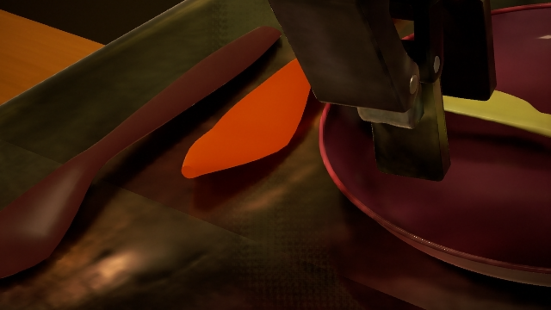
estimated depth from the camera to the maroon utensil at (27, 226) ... 63.9 cm
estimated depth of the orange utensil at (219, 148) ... 67.0 cm
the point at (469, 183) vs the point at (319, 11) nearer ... the point at (319, 11)
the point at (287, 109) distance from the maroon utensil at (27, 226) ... 11.5 cm
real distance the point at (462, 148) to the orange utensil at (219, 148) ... 8.9 cm
